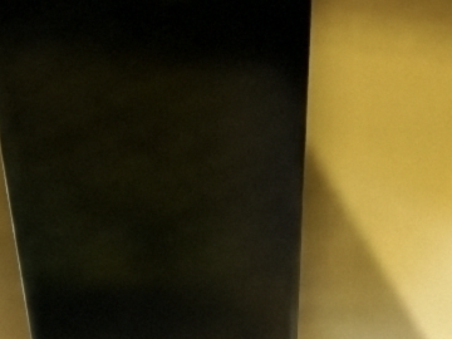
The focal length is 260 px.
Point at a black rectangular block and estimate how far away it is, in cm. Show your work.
Location: (171, 106)
Opposite edges: (2, 165), (305, 165)
Size in the image = 305 - 2 = 303 px
Real size ≈ 5.8 cm
Distance = focal length × real size / size in the image = 260 × 5.8 / 303 = 5.0 cm
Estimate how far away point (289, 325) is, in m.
0.061
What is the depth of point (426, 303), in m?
0.090
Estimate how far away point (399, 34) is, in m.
0.070
